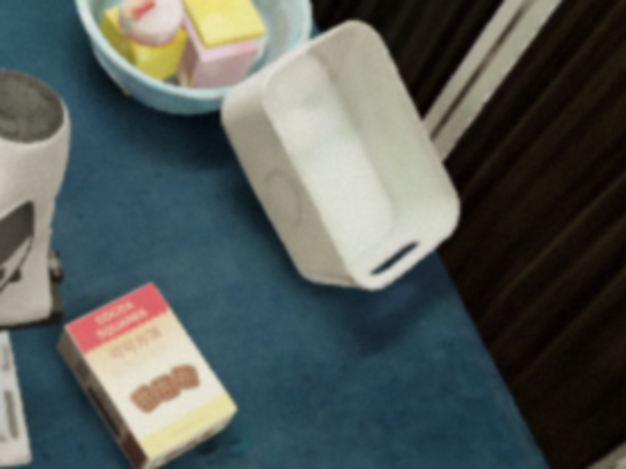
- camera distance difference the toy cake at <146, 10> vs the spot at <58, 274>: 0.25 metres
- the snack box at <130, 338> depth from viewpoint: 1.27 metres
- the white plastic bin at <333, 112> distance from lens: 1.45 metres
- est. distance the white plastic bin at <333, 112> to the snack box at <130, 338>: 0.35 metres
- depth to the spot at <114, 80>: 1.47 metres
- the spot at <142, 165> camera range: 1.43 metres
- the spot at <620, 110> / the spot at <58, 274> distance: 0.59 metres
